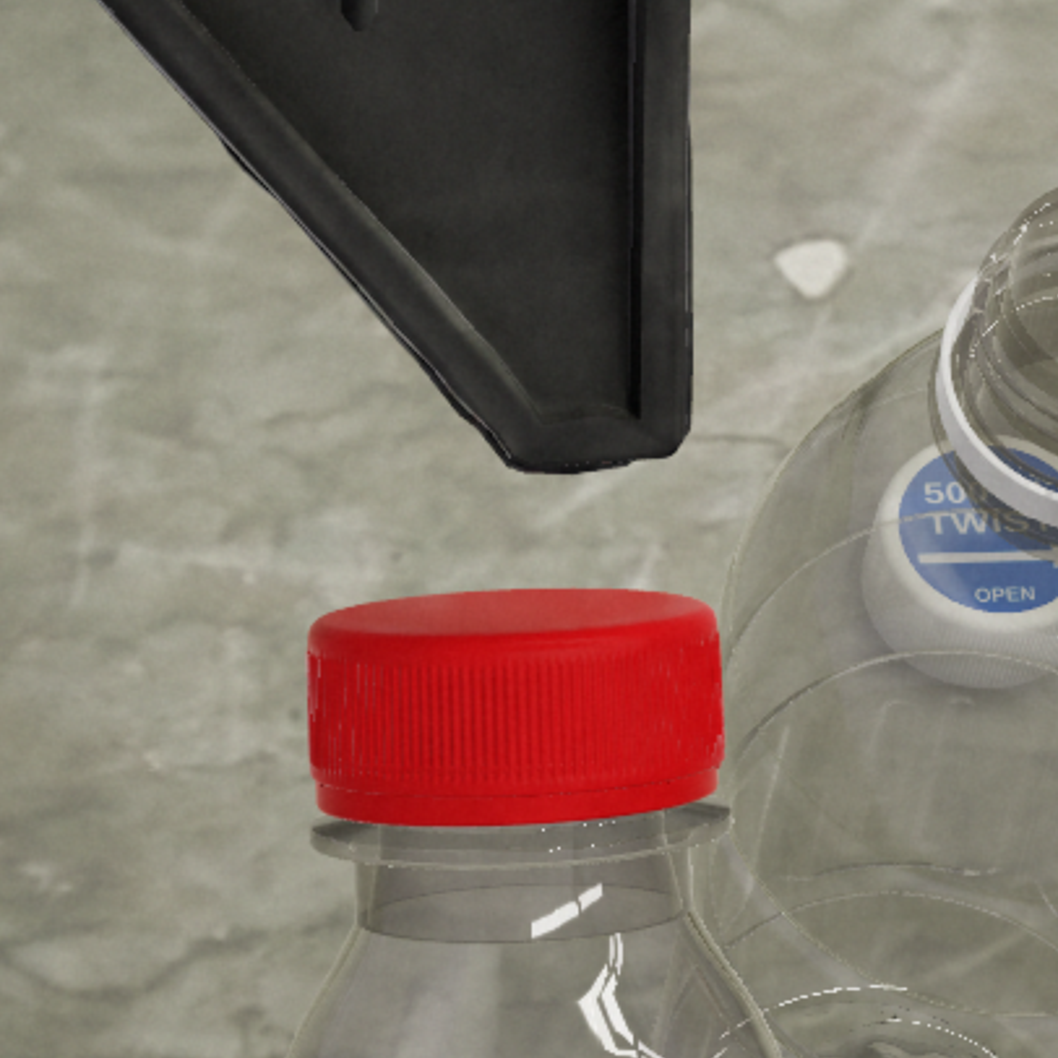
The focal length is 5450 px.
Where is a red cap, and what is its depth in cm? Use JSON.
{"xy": [655, 725], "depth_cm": 40.4}
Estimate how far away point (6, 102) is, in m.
0.73
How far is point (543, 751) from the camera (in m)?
0.40
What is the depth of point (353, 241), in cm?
37.3
